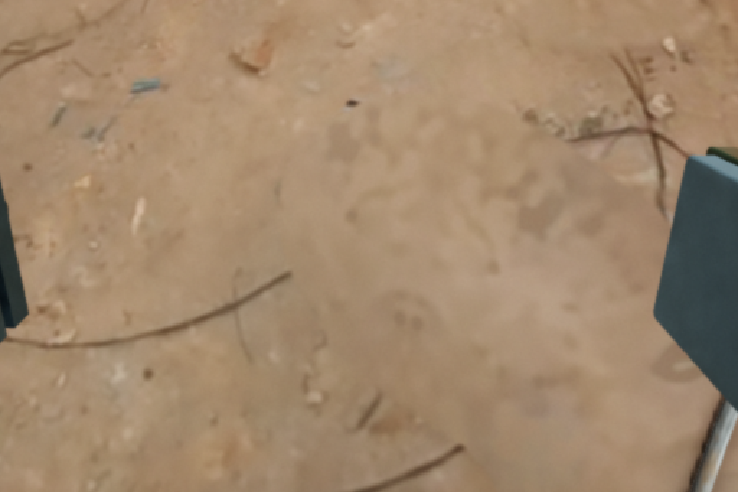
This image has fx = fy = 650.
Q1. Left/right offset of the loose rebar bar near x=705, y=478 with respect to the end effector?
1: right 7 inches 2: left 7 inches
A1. 1

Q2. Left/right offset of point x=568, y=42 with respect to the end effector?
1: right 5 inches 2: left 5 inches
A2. 1

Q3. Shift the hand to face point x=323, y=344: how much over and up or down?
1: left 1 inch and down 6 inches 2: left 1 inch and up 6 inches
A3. 1

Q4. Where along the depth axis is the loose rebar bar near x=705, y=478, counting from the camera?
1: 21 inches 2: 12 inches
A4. 2

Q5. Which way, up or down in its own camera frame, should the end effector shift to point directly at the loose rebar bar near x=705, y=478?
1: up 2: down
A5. 2

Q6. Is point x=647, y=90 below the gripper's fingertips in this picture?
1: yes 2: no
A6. 2

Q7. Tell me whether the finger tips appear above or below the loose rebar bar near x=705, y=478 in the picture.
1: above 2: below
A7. 1

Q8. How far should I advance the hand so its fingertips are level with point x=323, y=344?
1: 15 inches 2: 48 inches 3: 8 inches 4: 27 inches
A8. 3

